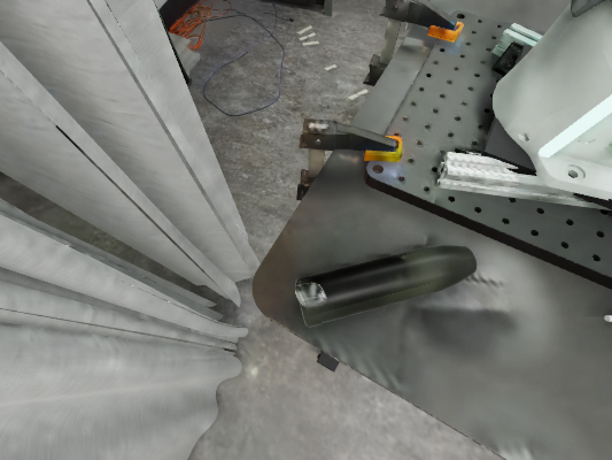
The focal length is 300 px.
As the crow flies, the dark olive-green cylinder near <424, 262> to the point at <97, 407> is 23.1 inches.
The vector from the point at <309, 423> to the point at <340, 373> has a length of 7.8 inches.
The distance between the lens and the point at <340, 373> is 43.6 inches.
Between the dark olive-green cylinder near <424, 262> and the point at <438, 82>, the object deeper in the scene is the point at <438, 82>.
The Euclidean distance from the point at <438, 82> to the point at <100, 374> measures 22.2 inches.
Comparing the point at <52, 428> and the point at <97, 407>, the smaller distance from the camera belongs to the point at <52, 428>.
In the comparison between the point at <309, 423> and the point at <100, 374>, the closer to the camera is the point at <100, 374>.
